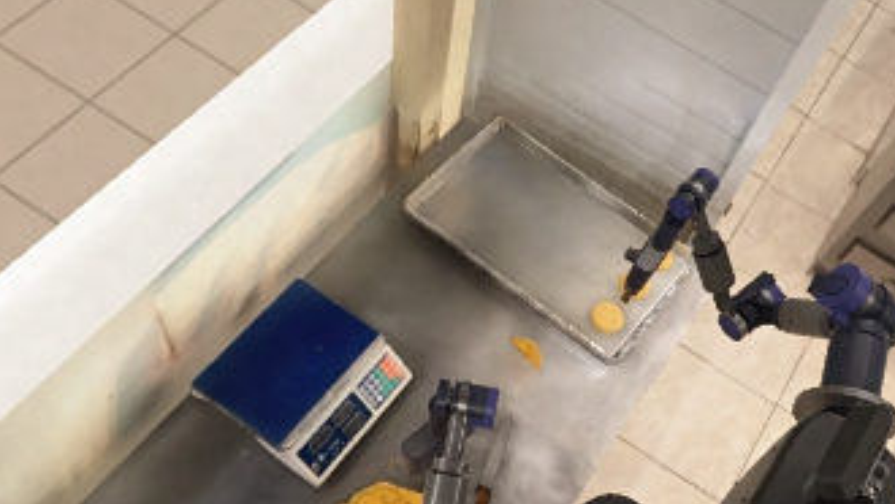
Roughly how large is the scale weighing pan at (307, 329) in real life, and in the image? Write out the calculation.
True span ≈ 32.0 cm
Edge pixels: (236, 421), (339, 306)
Span in the image = sqrt((339 - 236)^2 + (421 - 306)^2) = 154 px
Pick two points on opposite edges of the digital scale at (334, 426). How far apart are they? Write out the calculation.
True span ≈ 32.8 cm
Edge pixels: (287, 465), (398, 355)
Span in the image = sqrt((398 - 287)^2 + (465 - 355)^2) = 156 px
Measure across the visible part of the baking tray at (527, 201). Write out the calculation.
True span ≈ 63.7 cm
Edge pixels: (450, 157), (658, 310)
Span in the image = sqrt((658 - 450)^2 + (310 - 157)^2) = 258 px
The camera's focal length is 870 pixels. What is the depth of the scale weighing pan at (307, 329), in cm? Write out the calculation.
Distance = focal length * true span / span in the image = 870 * 32.0 / 154 = 180.8 cm
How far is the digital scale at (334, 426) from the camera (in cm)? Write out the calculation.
Distance = focal length * true span / span in the image = 870 * 32.8 / 156 = 182.9 cm
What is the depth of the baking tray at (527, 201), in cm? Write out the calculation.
Distance = focal length * true span / span in the image = 870 * 63.7 / 258 = 214.8 cm
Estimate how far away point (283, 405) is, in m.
1.72
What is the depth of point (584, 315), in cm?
203.0
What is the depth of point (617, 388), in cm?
200.2
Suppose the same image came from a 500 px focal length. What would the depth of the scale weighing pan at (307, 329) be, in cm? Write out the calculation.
Distance = focal length * true span / span in the image = 500 * 32.0 / 154 = 103.9 cm
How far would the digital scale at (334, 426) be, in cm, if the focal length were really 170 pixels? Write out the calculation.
Distance = focal length * true span / span in the image = 170 * 32.8 / 156 = 35.7 cm
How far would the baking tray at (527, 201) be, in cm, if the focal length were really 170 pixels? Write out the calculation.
Distance = focal length * true span / span in the image = 170 * 63.7 / 258 = 42.0 cm
